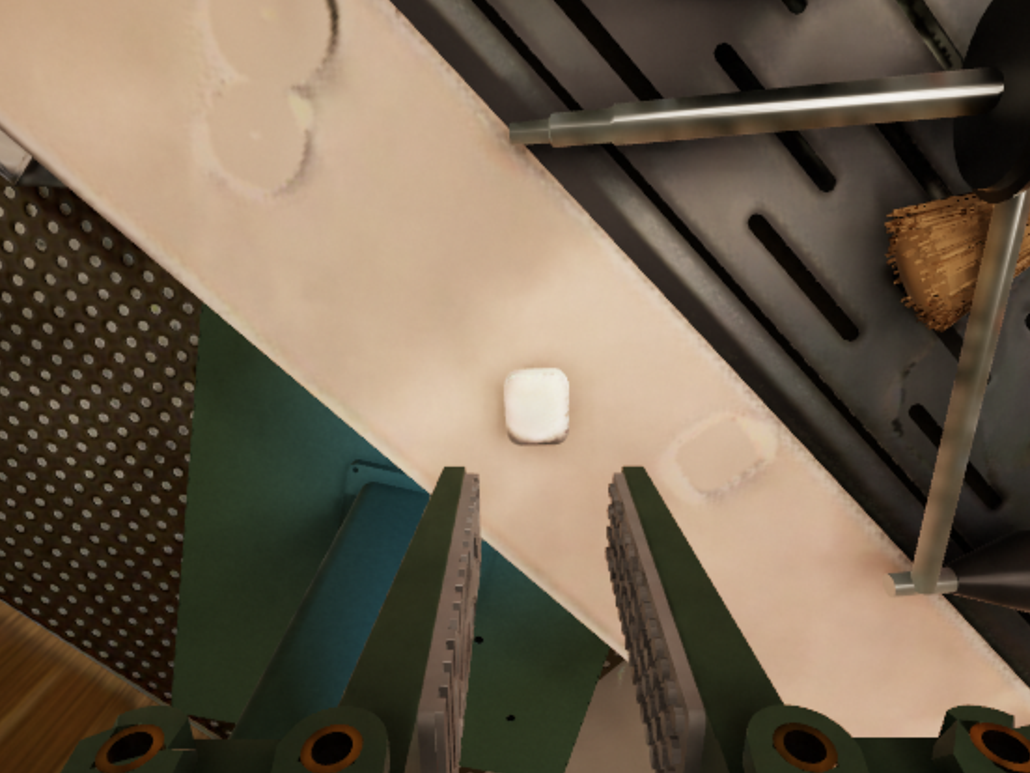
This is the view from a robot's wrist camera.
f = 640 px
Input: gripper aperture needed for the small white block at x=532, y=393?
(a) 3.1 cm
(b) 1.6 cm
Output: b
